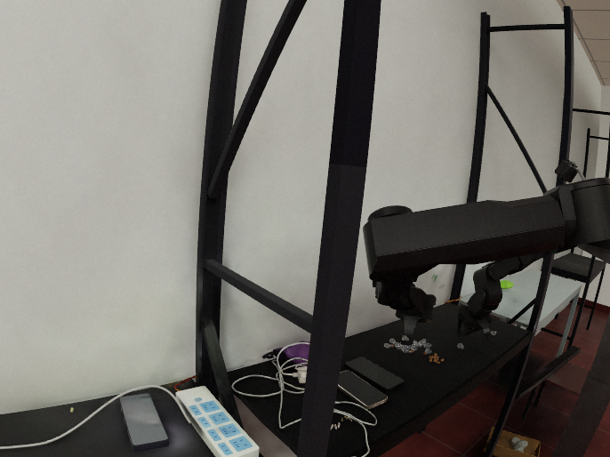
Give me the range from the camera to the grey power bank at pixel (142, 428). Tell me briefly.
The grey power bank at pixel (142, 428) sits about 62.1cm away.
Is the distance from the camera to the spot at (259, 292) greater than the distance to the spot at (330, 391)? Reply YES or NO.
YES
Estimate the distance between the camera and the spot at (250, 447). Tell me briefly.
60.8cm, roughly.
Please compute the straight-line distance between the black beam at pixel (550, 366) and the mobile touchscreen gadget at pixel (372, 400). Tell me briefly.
About 148.1cm, straight-line.
